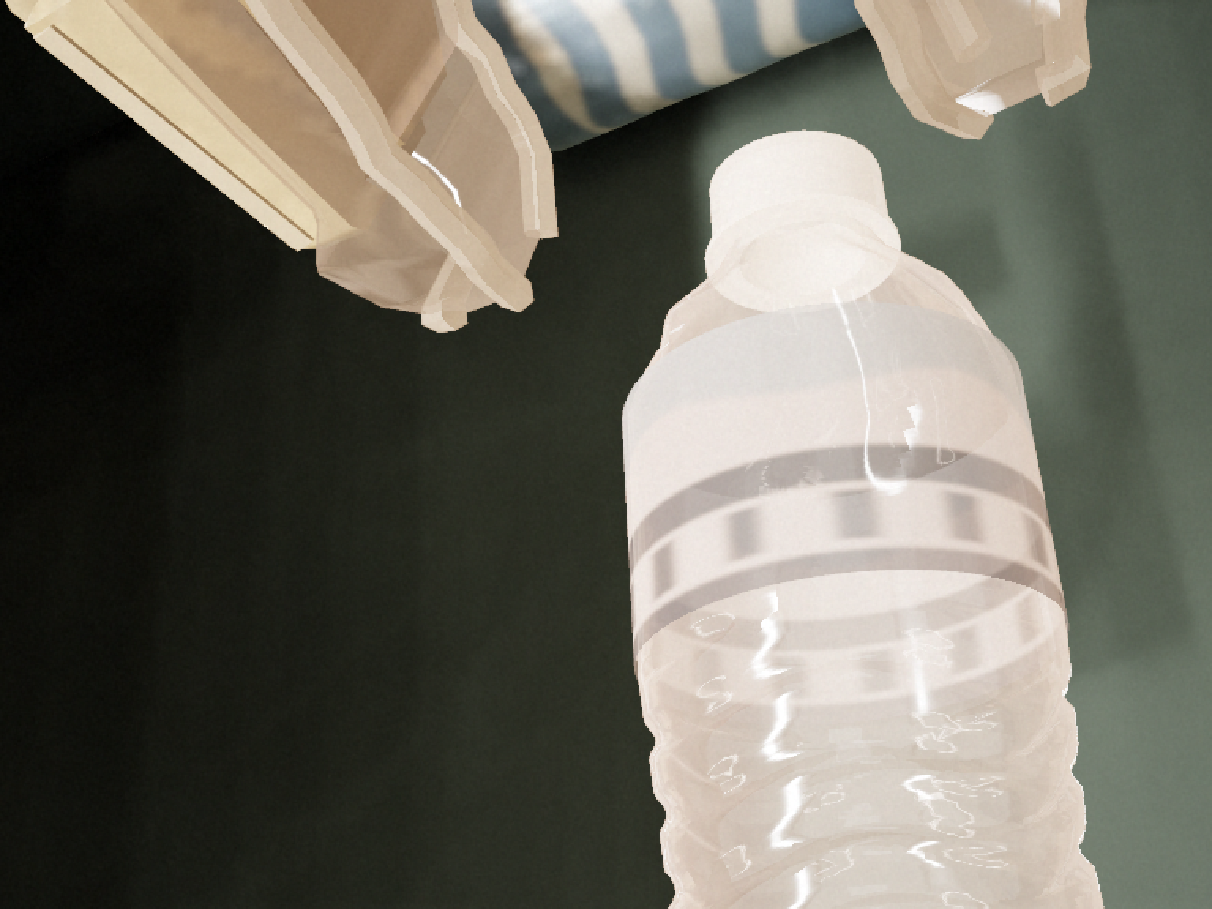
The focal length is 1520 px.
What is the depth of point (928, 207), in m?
0.280
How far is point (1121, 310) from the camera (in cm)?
25.4
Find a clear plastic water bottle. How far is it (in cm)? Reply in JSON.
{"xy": [802, 692], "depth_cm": 18.5}
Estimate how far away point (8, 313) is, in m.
0.406
